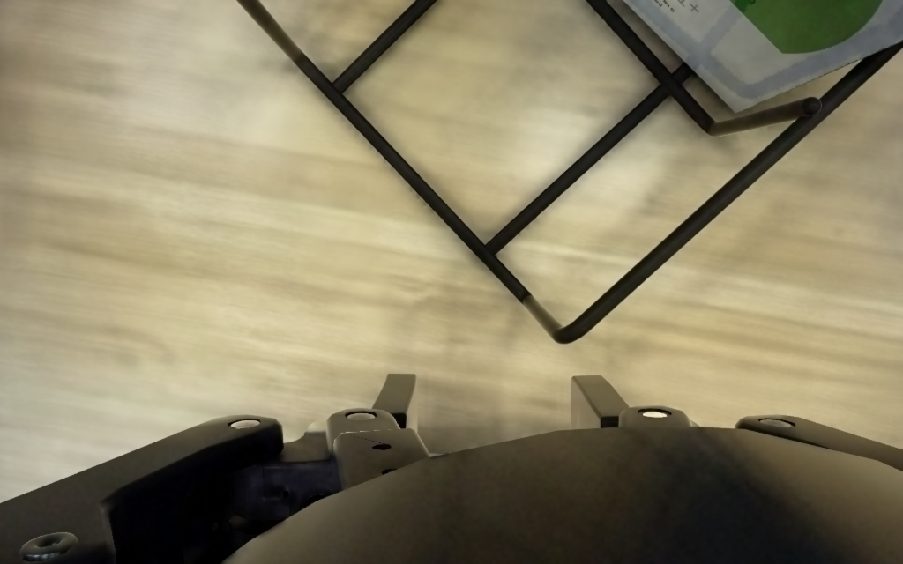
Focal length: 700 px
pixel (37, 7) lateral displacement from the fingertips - 120 mm to the left.
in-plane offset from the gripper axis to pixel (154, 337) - 92 mm to the left, 15 mm up.
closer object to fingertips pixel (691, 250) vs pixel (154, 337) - Pixel (691, 250).
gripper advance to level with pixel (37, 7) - 27 mm.
